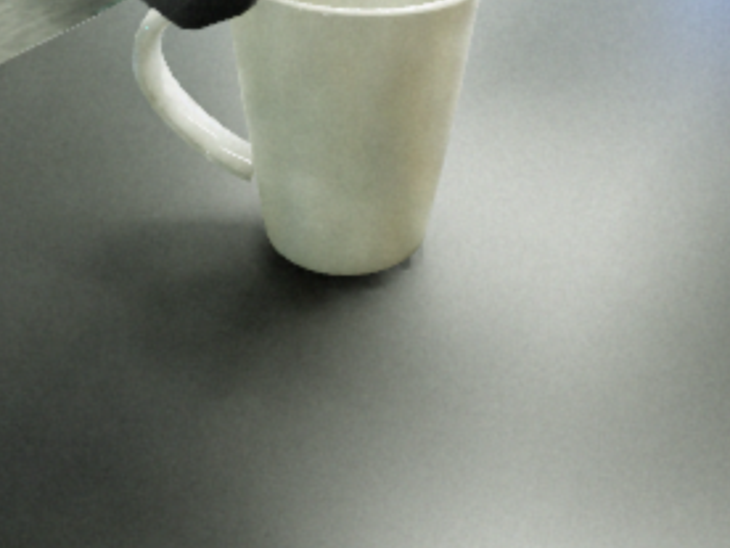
Depth-wise, the spot at (292,295) or the spot at (313,35): which comes first? -> The spot at (313,35) is closest.
Could you check which is nearer to the camera, the white mug at (337,117) or the spot at (691,221)? -> The white mug at (337,117) is closer.
Depth reading at the spot at (152,406)? A rough figure will do. -> 31 cm or so.
What's the distance between the white mug at (337,117) and the spot at (152,406)? A rough figure will do. -> Around 10 cm.
How far does the camera sit from the spot at (88,443)? A rough figure will do. -> Depth: 30 cm.
Relative to the camera, is the spot at (599,93) farther off than the spot at (366,56)? (yes/no) -> yes
What is the direct line distance between the spot at (599,93) and the spot at (366,56)? A rough figure will do. -> Around 21 cm, point to point.
How far does the spot at (88,443) sit from the spot at (691,221)? A rough figure will do. -> Around 24 cm.
